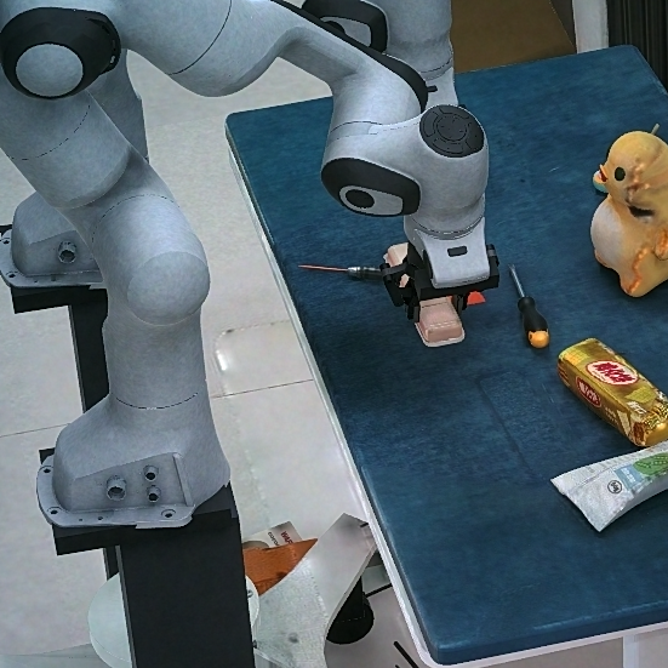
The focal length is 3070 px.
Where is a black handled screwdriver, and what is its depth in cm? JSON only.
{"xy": [531, 320], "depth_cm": 378.0}
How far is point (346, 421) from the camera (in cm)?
367.6
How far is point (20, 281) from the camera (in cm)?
390.0
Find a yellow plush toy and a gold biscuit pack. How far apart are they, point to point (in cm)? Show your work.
Yellow plush toy: pixel (652, 239), depth ≈ 380.9 cm
Gold biscuit pack: pixel (597, 378), depth ≈ 364.2 cm
Gap in the image plane ≈ 18.8 cm
Depth gap = 380.9 - 364.2 = 16.7 cm
Total distance = √(gap in the image plane² + depth gap²) = √(18.8² + 16.7²) = 25.1 cm
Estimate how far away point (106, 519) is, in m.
3.496
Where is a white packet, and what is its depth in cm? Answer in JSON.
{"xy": [660, 467], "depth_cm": 350.8}
